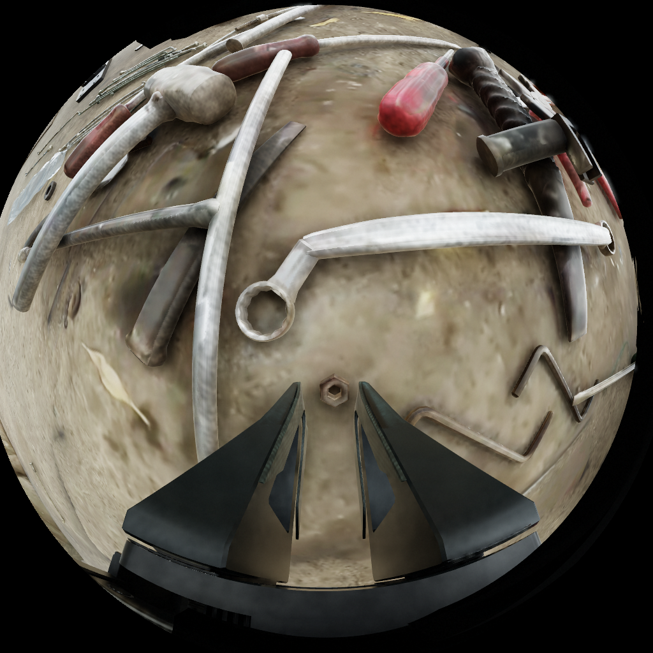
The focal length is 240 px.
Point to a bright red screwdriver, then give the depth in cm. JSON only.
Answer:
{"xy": [399, 103], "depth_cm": 7.7}

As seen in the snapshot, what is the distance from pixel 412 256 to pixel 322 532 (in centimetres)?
16.8

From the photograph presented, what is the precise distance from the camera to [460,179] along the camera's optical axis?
10.4 centimetres

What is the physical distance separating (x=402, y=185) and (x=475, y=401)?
0.122m

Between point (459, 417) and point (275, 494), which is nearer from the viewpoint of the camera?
point (275, 494)

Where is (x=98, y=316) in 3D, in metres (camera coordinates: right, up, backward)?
(-0.161, 0.007, -0.112)

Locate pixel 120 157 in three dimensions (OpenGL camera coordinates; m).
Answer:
(-0.144, 0.118, -0.090)

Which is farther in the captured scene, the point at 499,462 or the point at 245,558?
the point at 499,462

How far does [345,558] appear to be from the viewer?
108 millimetres

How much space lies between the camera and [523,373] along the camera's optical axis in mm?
101

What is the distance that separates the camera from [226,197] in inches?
3.36

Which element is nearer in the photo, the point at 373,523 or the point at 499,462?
the point at 373,523

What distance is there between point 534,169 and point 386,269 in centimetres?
13.0

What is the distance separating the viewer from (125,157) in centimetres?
10.2

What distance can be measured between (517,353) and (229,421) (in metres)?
0.164

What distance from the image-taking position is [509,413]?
10.5 centimetres

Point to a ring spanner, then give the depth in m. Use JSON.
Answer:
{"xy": [502, 226], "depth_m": 0.082}

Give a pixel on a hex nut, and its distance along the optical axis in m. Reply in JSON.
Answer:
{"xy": [323, 396], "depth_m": 0.102}

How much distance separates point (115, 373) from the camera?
0.113 m

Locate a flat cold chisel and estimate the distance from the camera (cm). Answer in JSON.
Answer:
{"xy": [178, 289], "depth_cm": 9.8}

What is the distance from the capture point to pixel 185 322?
0.362 ft

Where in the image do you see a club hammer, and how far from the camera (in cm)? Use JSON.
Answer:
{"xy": [202, 104], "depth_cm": 8.4}
